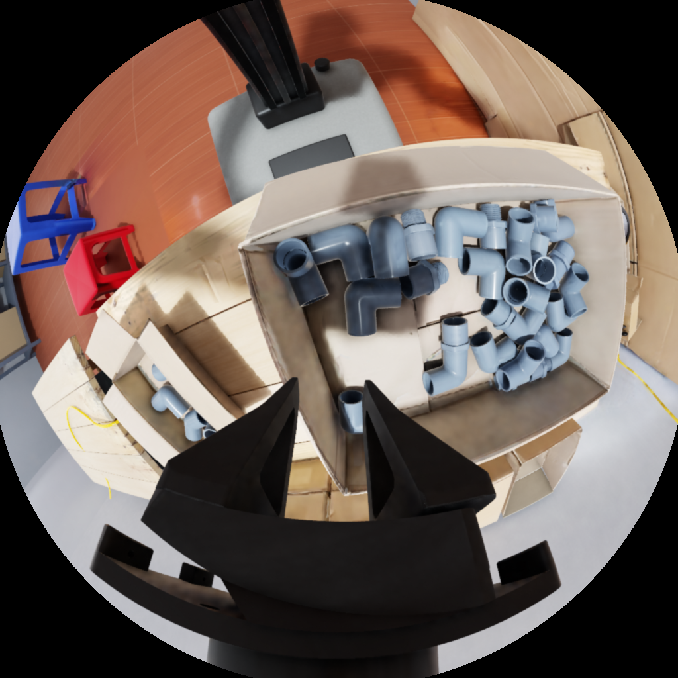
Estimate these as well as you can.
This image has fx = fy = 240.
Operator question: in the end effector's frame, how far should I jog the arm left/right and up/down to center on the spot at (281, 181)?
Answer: Left 45 mm, then up 108 mm.
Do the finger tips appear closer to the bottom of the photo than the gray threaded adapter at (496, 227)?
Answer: Yes.
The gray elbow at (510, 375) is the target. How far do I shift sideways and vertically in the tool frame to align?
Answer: Right 172 mm, then down 49 mm.
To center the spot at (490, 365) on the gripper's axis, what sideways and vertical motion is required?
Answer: Right 158 mm, then down 51 mm.
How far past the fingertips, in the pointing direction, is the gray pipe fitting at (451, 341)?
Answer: 88 mm.
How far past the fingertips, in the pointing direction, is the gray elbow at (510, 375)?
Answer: 62 mm.
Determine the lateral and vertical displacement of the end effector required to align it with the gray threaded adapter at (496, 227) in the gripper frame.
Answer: Right 139 mm, then up 81 mm.
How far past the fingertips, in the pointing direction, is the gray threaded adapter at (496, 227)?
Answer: 100 mm.
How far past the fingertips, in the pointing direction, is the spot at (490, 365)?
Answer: 81 mm.
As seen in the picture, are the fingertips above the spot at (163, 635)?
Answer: Yes.
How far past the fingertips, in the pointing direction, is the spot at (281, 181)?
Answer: 122 mm.
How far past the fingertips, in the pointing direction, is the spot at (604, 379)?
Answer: 18 mm.
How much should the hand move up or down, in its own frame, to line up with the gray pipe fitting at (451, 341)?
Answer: Down 26 mm.
